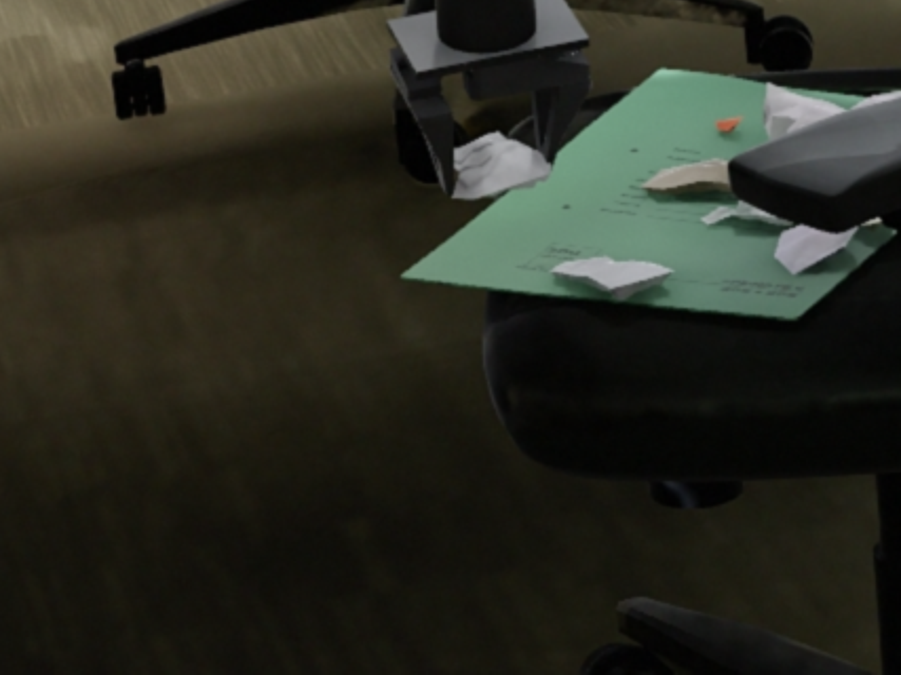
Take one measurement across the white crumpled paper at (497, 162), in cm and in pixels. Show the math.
True span ~ 4.8 cm
Opposite edges: (460, 171), (540, 154)
Span in pixels = sqrt((540 - 460)**2 + (171 - 154)**2) = 82 px
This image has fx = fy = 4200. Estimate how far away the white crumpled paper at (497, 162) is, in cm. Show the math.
Depth = focal length * true span / span in pixels = 4200 * 4.8 / 82 = 245.9 cm
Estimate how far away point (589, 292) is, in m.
2.45
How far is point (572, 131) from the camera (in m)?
2.73
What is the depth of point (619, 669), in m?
2.98
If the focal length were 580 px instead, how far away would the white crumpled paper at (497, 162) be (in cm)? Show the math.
Depth = focal length * true span / span in pixels = 580 * 4.8 / 82 = 34.0 cm
